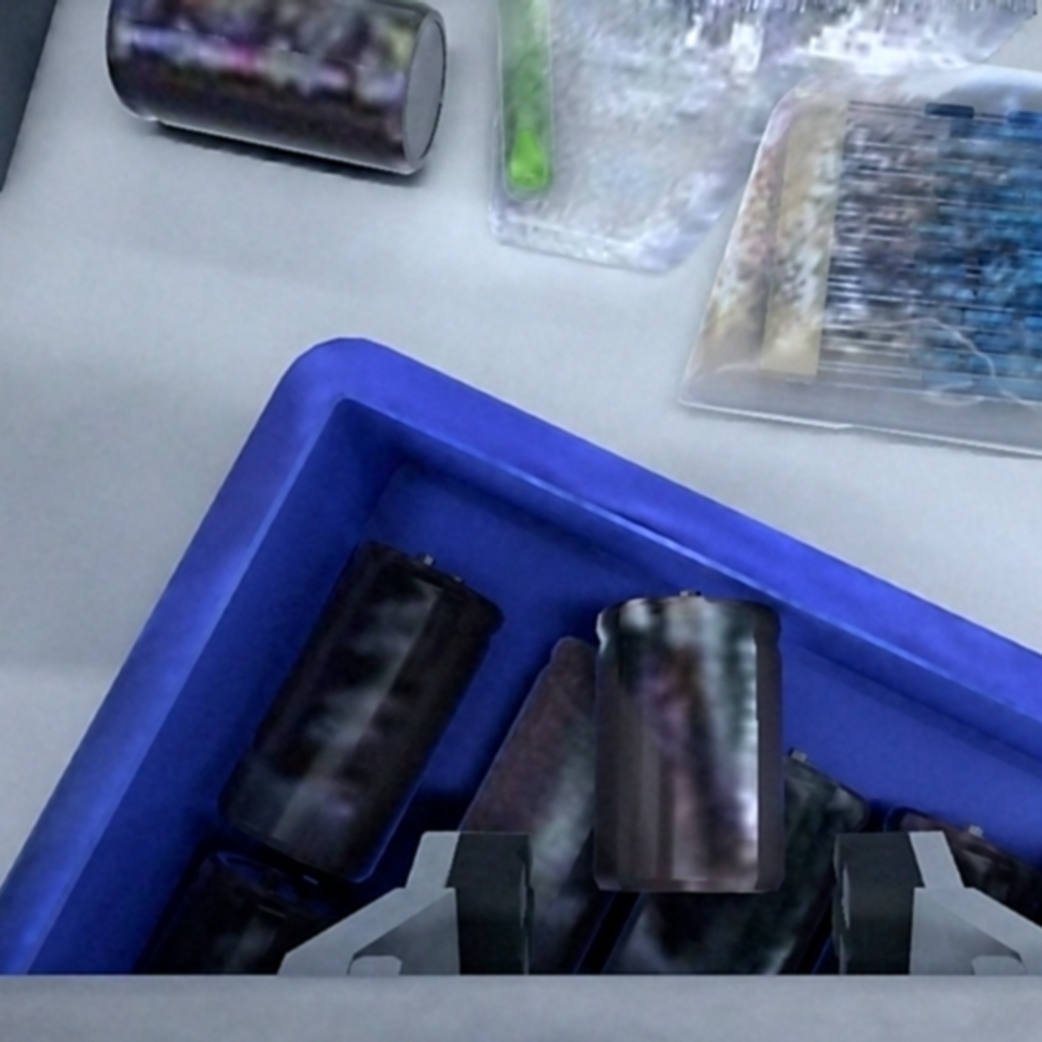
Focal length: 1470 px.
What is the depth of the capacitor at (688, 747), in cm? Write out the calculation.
Actual span ≈ 4.1 cm
Opposite edges: (688, 590), (688, 892)
Apparent span = 892 - 590 = 302 px
Depth = focal length · actual span / apparent span = 1470 · 4.1 / 302 = 20.0 cm
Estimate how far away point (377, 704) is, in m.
0.230
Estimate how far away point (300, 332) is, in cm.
27.2
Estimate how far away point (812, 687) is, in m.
0.256
